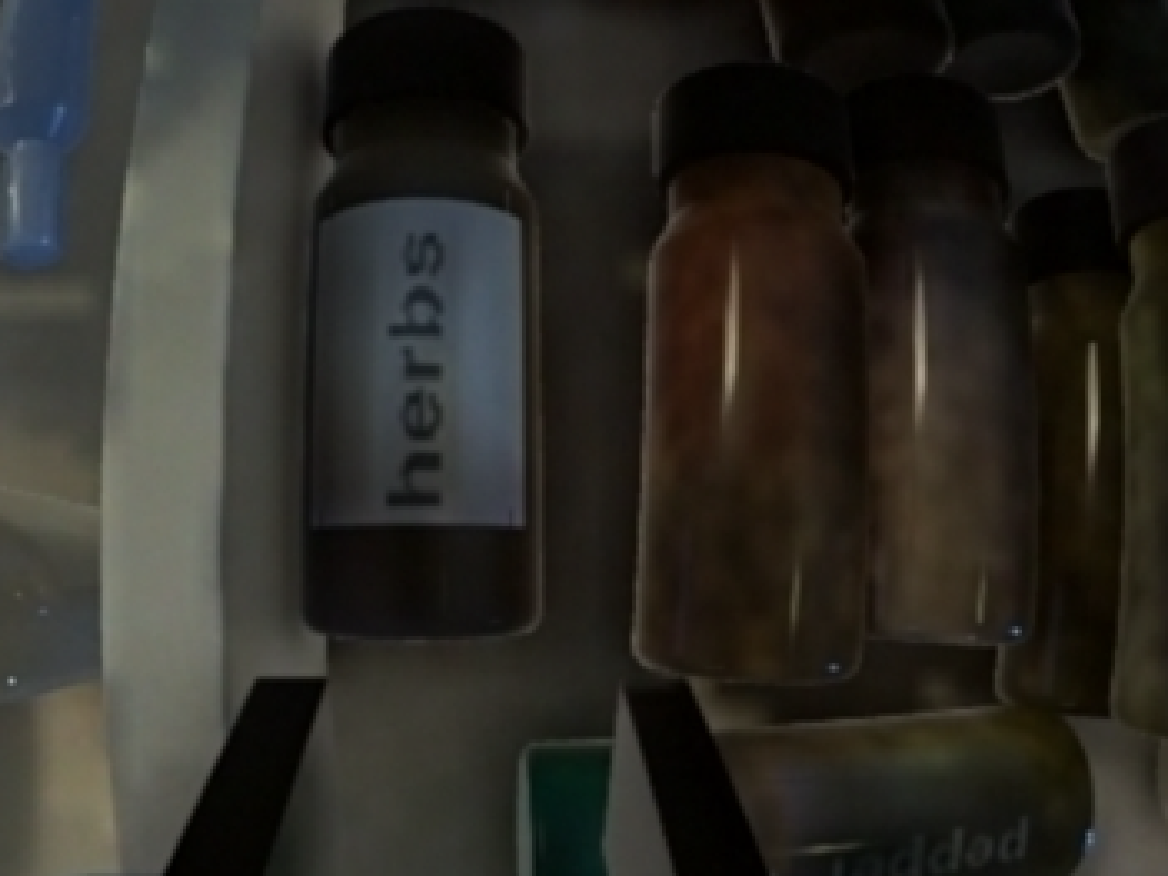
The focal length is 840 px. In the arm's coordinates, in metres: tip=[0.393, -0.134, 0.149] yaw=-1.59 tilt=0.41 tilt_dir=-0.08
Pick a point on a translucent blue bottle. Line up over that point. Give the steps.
Translucent blue bottle: at (31, 28)
Where the gripper would land: (468, 667)
Offset right in the picture: about -0.098 m
Offset up in the picture: about 0.137 m
Picture right, in the arm's axes = (cos(yaw), sin(yaw)) = (cos(-1.59), sin(-1.59)) = (-0.019, -1.000)
Picture up, in the arm's axes = (-sin(yaw), cos(yaw)) = (1.000, -0.019)
Move = offset right * picture right + offset up * picture up = -0.098 * (-0.019, -1.000) + 0.137 * (1.000, -0.019) = (0.139, 0.095) m
Goal = tip + move = (0.393, -0.134) + (0.139, 0.095) = (0.532, -0.039) m
Distance to move = sqrt(0.139^2 + 0.095^2) = 0.168 m
Lined up to begin with (within 0.02 m)? 0.168 >= 0.02, so no
